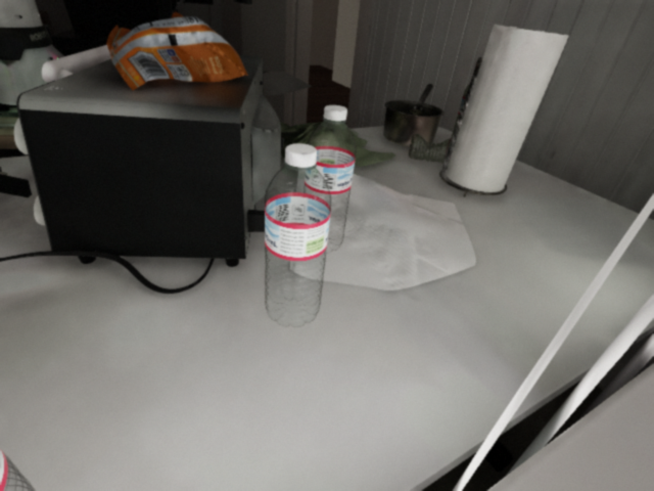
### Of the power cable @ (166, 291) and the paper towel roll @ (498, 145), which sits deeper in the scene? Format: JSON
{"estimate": "paper towel roll"}

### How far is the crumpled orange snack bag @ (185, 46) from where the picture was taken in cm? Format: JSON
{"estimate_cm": 42.9}

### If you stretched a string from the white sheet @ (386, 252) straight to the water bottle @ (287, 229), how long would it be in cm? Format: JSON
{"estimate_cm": 24.1}

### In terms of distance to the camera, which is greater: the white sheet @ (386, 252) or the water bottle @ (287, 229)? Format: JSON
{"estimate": "white sheet"}

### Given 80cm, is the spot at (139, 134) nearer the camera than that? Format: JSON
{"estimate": true}

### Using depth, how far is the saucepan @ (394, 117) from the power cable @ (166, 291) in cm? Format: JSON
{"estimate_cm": 71.3}

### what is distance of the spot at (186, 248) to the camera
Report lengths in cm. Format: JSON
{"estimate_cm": 44.0}

